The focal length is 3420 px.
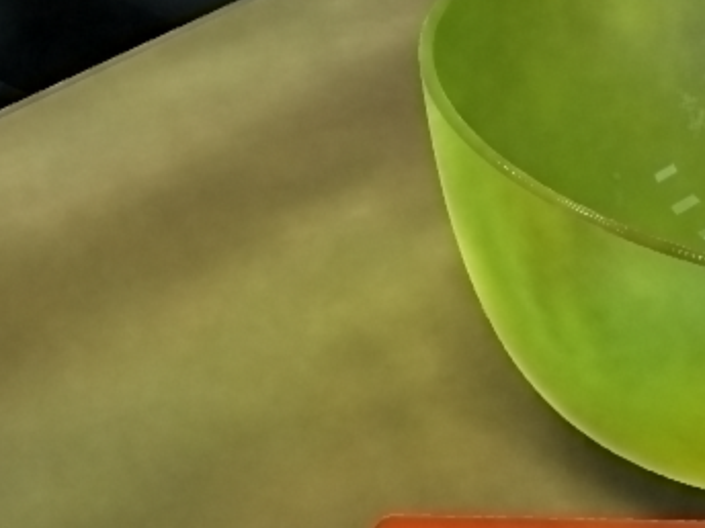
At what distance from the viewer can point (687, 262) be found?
0.484 meters

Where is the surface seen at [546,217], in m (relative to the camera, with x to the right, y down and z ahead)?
(0.028, -0.007, 0.496)

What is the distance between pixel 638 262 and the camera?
48.9 centimetres

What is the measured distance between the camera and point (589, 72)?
1.906 feet

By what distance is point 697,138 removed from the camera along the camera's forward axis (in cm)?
59.0

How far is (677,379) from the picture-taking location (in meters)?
0.502

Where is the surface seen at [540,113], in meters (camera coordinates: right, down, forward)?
(0.032, -0.025, 0.575)

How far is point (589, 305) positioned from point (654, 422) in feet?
0.078

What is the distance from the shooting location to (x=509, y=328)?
526mm

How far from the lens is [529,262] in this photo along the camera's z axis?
0.506 m

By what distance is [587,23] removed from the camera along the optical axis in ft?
1.900

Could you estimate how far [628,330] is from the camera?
49.9 cm

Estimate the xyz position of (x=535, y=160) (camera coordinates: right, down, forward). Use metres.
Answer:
(0.031, -0.017, 0.574)

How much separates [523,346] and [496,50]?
0.204 feet

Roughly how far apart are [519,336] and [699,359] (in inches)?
1.46
